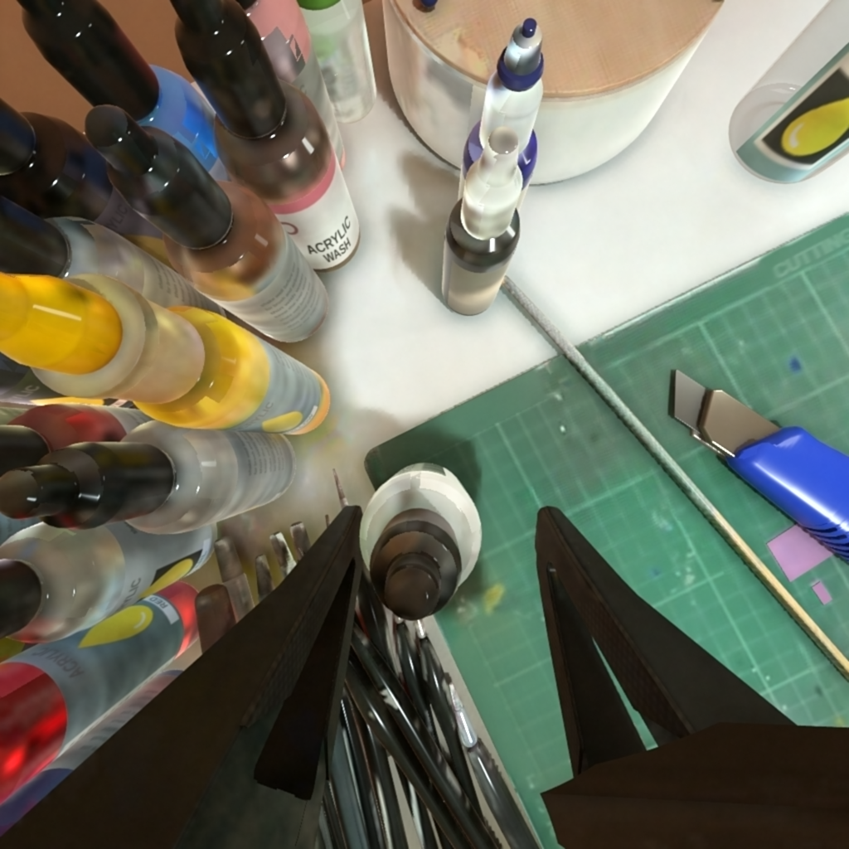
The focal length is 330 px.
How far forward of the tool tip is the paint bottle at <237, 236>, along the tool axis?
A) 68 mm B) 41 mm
B
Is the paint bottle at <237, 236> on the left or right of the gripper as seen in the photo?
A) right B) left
B
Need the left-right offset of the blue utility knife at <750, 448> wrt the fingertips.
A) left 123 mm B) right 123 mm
B
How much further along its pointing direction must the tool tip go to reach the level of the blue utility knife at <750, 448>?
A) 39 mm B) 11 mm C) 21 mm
A
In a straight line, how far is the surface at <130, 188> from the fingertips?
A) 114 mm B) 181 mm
A
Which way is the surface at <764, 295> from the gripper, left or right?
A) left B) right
B
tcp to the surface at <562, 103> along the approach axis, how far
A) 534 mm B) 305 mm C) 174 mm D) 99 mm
D
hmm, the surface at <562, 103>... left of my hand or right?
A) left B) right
B
